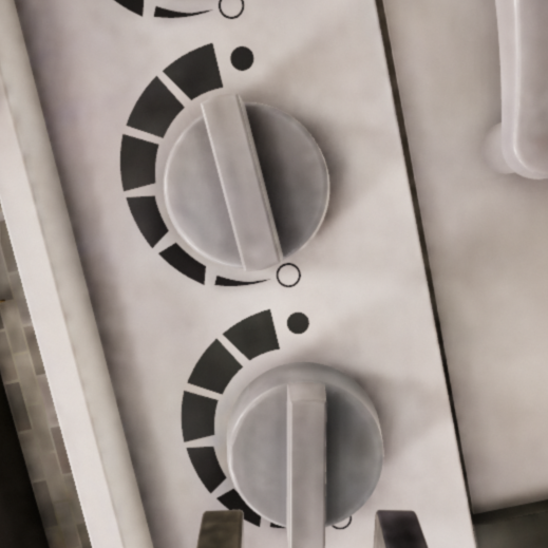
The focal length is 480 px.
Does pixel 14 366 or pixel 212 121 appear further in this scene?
pixel 14 366

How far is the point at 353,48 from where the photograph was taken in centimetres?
12.2

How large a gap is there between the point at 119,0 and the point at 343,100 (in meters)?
0.063

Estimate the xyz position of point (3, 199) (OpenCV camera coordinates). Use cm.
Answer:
(-6.4, -1.8, 11.4)

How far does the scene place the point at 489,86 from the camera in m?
0.125

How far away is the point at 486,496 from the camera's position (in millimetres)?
141

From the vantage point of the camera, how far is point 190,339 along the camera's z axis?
13.3 cm

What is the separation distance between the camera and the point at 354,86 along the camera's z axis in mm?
123

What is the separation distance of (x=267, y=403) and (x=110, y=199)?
0.222ft

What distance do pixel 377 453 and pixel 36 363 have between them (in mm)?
373

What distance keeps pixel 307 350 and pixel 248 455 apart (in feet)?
0.102

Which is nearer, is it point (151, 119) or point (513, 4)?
point (513, 4)

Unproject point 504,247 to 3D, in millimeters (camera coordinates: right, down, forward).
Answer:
(64, -7, 131)

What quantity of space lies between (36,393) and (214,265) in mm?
360

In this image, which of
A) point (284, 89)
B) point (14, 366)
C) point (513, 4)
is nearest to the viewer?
point (513, 4)

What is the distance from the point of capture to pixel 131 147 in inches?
4.96

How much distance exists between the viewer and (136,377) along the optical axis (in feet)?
0.440

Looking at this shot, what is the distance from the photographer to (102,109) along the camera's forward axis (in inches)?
4.93

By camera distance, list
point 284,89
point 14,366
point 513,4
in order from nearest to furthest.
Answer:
point 513,4 → point 284,89 → point 14,366

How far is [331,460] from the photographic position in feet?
0.403

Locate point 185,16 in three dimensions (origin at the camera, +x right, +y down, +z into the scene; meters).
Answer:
(-0.023, -0.066, 0.122)
